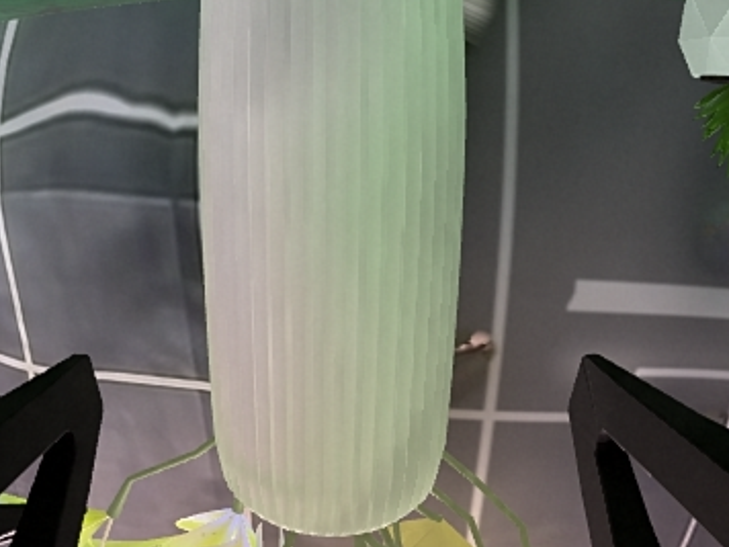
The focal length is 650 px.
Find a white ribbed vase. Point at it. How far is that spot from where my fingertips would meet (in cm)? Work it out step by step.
Where the fingertips would meet: pixel (336, 385), depth: about 11.5 cm
White ribbed vase: pixel (334, 9), depth: about 14.0 cm
Forward = object depth - fingertip depth = 14.0 - 11.5 = 2.5 cm
Right of the fingertips: about 0.1 cm
Down from the fingertips: about -7.9 cm
Distance = sqrt(forward^2 + right^2 + down^2) = sqrt(2.5^2 + 0.1^2 + (-7.9)^2) = 8.3 cm
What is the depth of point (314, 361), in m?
0.16
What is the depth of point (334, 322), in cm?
15.6
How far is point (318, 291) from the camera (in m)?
0.15
